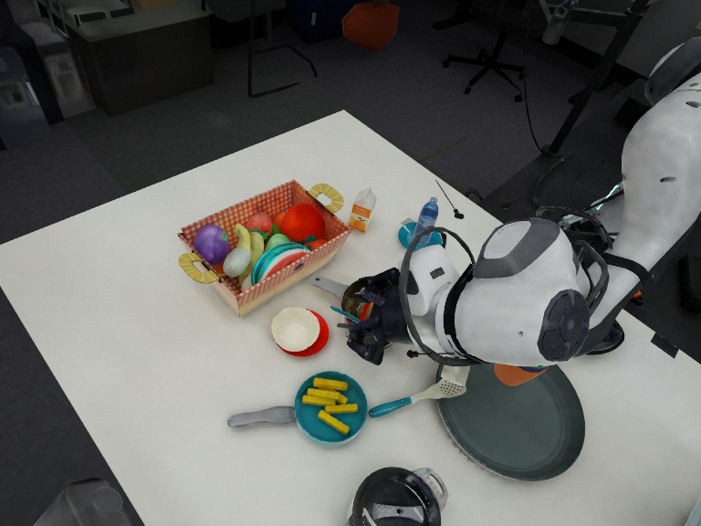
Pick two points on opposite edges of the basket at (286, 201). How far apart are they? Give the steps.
Actual span ≈ 18.8 cm
Edges: (247, 199), (286, 288)
Span in the image = √((286 − 247)² + (288 − 199)²) = 97 px
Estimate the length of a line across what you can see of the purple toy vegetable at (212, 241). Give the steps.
Actual span ≈ 6.7 cm
Edges: (200, 229), (226, 256)
Span in the image = √((226 − 200)² + (256 − 229)²) = 37 px
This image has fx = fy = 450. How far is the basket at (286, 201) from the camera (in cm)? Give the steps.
Depth = focal length × actual span / span in the image = 450 × 18.8 / 97 = 87.2 cm
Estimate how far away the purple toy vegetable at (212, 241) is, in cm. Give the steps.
Depth = focal length × actual span / span in the image = 450 × 6.7 / 37 = 81.5 cm
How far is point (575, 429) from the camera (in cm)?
73.1
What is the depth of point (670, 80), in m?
0.603
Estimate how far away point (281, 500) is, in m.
0.621
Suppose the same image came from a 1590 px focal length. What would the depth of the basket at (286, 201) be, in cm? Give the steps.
Depth = focal length × actual span / span in the image = 1590 × 18.8 / 97 = 308.2 cm
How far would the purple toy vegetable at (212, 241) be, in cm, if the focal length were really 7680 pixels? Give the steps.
Depth = focal length × actual span / span in the image = 7680 × 6.7 / 37 = 1390.7 cm
